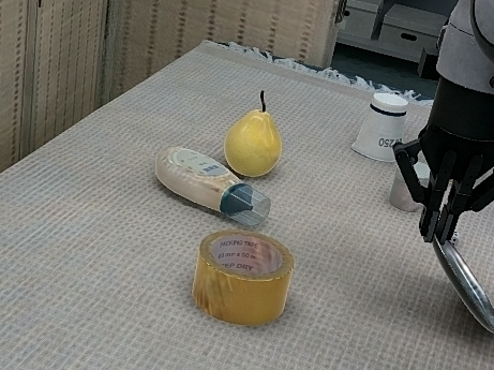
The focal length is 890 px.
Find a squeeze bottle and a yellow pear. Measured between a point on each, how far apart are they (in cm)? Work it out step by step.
Squeeze bottle: at (176, 171), depth ≈ 108.5 cm
Yellow pear: at (256, 134), depth ≈ 114.7 cm
Difference across the image ≈ 11.2 cm
Depth difference = 114.7 - 108.5 = 6.2 cm
Total distance = sqrt(difference across the image^2 + depth difference^2) = sqrt(11.2^2 + 6.2^2) = 12.8 cm
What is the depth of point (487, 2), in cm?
66.6
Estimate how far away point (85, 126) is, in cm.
124.2
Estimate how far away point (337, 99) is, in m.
1.498
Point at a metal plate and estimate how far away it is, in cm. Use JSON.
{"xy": [489, 314], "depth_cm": 97.3}
